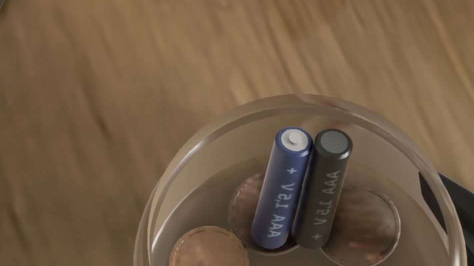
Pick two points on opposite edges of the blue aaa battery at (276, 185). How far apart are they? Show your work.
True span ≈ 1.0 cm
Opposite edges: (263, 182), (299, 192)
Apparent span = √((299 − 263)² + (192 − 182)²) = 37 px
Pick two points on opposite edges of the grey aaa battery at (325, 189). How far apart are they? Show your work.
True span ≈ 1.0 cm
Opposite edges: (303, 184), (340, 193)
Apparent span = √((340 − 303)² + (193 − 184)²) = 38 px
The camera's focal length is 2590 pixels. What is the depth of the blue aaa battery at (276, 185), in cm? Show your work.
Depth = focal length × true span ÷ apparent span = 2590 × 1.0 ÷ 37 = 70.0 cm
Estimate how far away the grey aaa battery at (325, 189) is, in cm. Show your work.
Depth = focal length × true span ÷ apparent span = 2590 × 1.0 ÷ 38 = 68.2 cm
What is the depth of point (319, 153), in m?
0.67
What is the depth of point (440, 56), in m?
0.74
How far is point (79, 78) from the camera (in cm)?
73.2
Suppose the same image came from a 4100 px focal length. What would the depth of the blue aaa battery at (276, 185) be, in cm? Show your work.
Depth = focal length × true span ÷ apparent span = 4100 × 1.0 ÷ 37 = 110.8 cm
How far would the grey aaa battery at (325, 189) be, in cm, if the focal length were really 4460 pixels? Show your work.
Depth = focal length × true span ÷ apparent span = 4460 × 1.0 ÷ 38 = 117.4 cm
